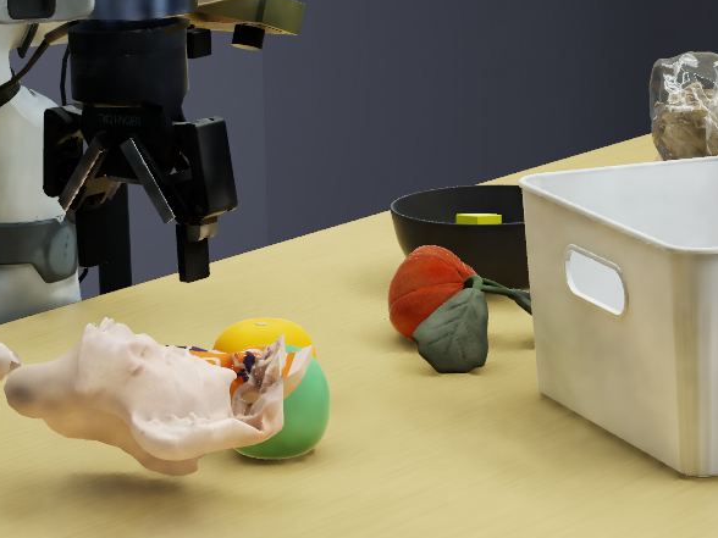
<question>Figure out whether the pale pink crumpled cloth @ <172, 384> or the red plush toy @ <445, 295> is nearer the camera.</question>
<answer>the pale pink crumpled cloth</answer>
<question>Figure out whether the surface at <458, 387> or the surface at <189, 172> is nearer the camera.</question>
<answer>the surface at <189, 172></answer>
<question>Figure out whether the surface at <369, 322> or the surface at <25, 528> is nearer the camera.</question>
<answer>the surface at <25, 528></answer>
<question>Figure out whether the surface at <543, 250> or the surface at <503, 194> is nearer the camera.</question>
<answer>the surface at <543, 250></answer>
<question>Report the point-to-point distance between the pale pink crumpled cloth @ <172, 384> and the red plush toy @ <445, 295>. (Unit: m)</question>
<answer>0.50 metres</answer>
<question>Work out how far the surface at <463, 378> is from the camera's viewpoint. (Unit: m)</question>
<answer>2.38 metres</answer>
